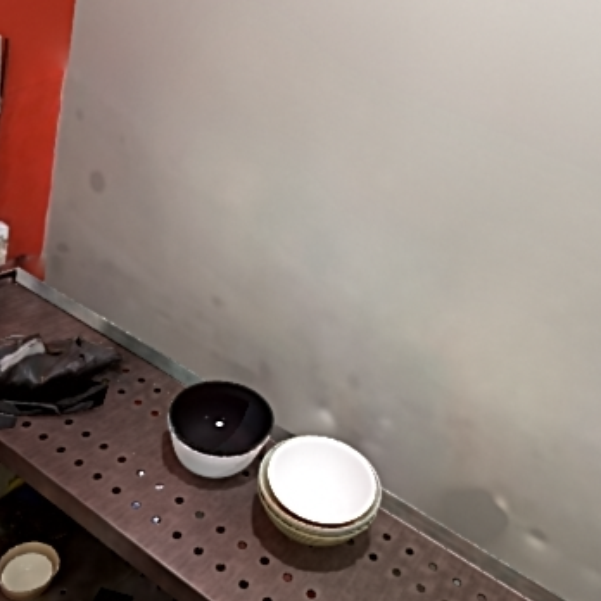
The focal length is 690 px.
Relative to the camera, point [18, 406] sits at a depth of 109 cm.
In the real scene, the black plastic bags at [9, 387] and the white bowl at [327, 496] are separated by 51 cm, point to point.
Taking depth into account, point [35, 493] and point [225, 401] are 47 cm apart.
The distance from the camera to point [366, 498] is 99 cm.
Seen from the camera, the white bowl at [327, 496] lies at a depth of 102 cm.
